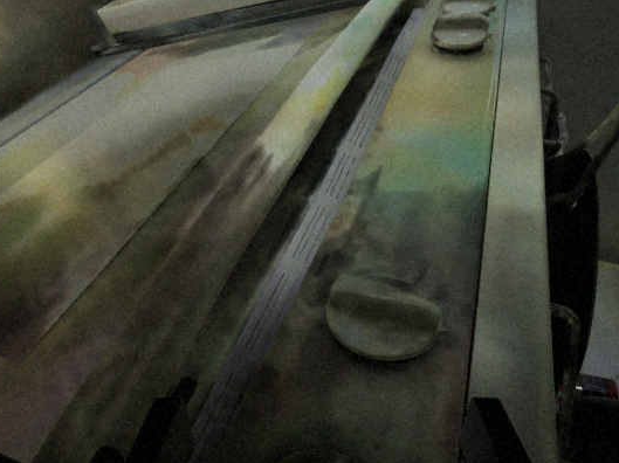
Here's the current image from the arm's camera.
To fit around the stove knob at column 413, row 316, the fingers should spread 53 mm.
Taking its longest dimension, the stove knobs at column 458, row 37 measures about 60 mm.
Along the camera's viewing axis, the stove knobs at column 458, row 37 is 378 mm out.
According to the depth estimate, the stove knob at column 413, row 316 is 166 mm from the camera.
